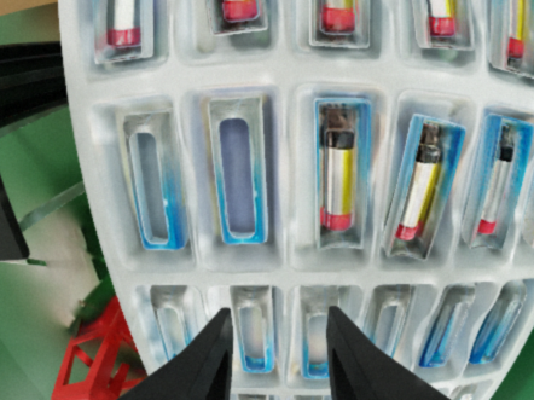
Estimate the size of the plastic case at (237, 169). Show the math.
Physical size ≈ 7.6 cm
Endpoints: (234, 96), (242, 244)
Size in pixels = √((242 − 234)² + (244 − 96)²) = 148 px
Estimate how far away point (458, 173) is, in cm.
16.3
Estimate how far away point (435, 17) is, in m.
0.125
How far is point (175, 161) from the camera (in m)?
0.170
